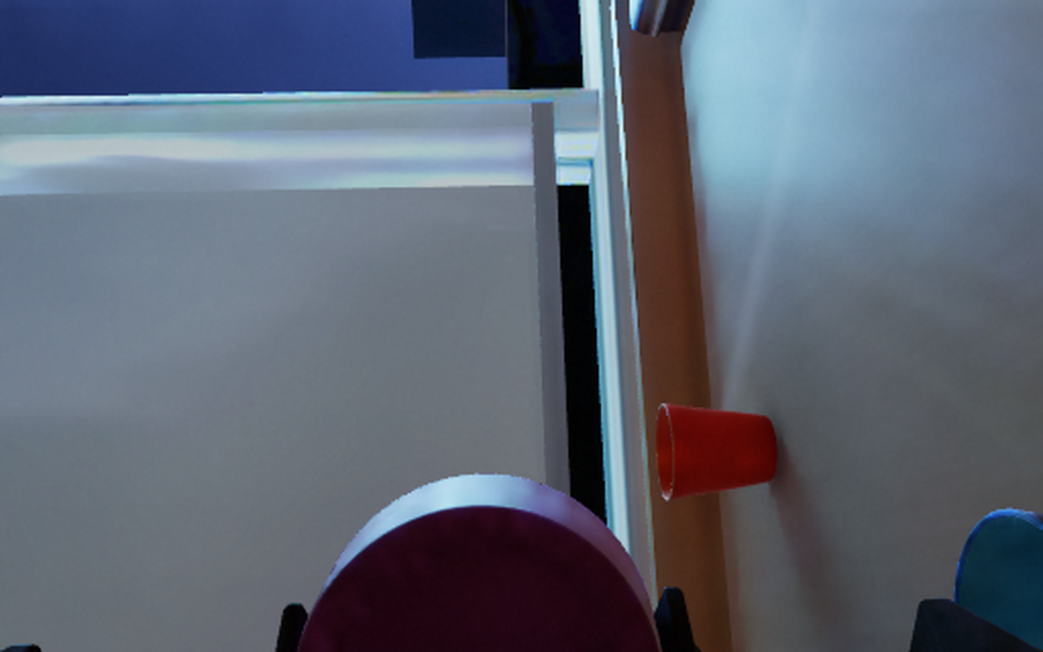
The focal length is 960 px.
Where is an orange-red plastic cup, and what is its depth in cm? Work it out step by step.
Pixel: (748, 445)
Edges: (717, 410), (717, 491)
Apparent span = 491 - 410 = 81 px
Actual span: about 6.2 cm
Distance from the camera = focal length * actual span / apparent span = 960 * 6.2 / 81 = 73.5 cm
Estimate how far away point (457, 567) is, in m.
0.14
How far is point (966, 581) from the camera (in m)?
0.28
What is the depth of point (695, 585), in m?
0.93
